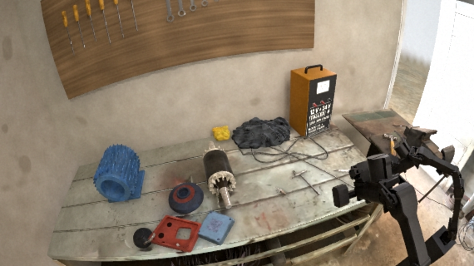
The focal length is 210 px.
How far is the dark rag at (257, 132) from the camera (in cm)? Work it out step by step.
Actual span ≈ 36.6 cm
Endpoints: (232, 133), (290, 131)
Apparent span = √((290 - 232)² + (133 - 131)²) = 58 px
Distance from the camera = focal length · actual span / apparent span = 210 · 36.6 / 58 = 132.5 cm
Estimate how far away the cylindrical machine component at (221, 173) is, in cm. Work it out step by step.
Actual span ≈ 12.7 cm
Endpoints: (206, 179), (231, 170)
Apparent span = √((231 - 206)² + (179 - 170)²) = 27 px
Distance from the camera = focal length · actual span / apparent span = 210 · 12.7 / 27 = 98.8 cm
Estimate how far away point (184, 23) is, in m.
0.898
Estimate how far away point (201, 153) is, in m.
1.236
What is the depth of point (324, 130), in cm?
134.3
